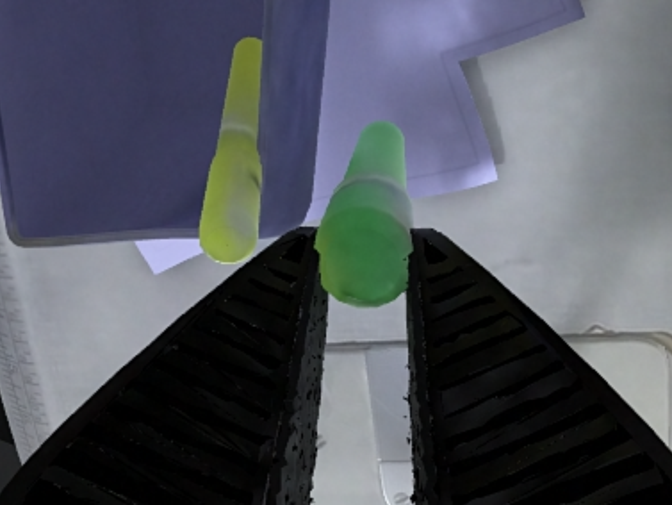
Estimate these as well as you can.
depth reading for the spot at (50, 227): 0.301 m
real distance the green marker at (373, 209) to the yellow marker at (236, 198): 0.099 m
front-most of the yellow marker at (236, 198), the spot at (54, 129): the yellow marker at (236, 198)
camera depth of the green marker at (373, 209): 0.119 m
the spot at (88, 4) vs the spot at (271, 11) depth delta: 0.074 m
d(the spot at (303, 184), the spot at (271, 11)): 0.063 m
the spot at (348, 129) camera distance: 0.340 m
distance between the spot at (88, 4) and the spot at (54, 129): 0.042 m
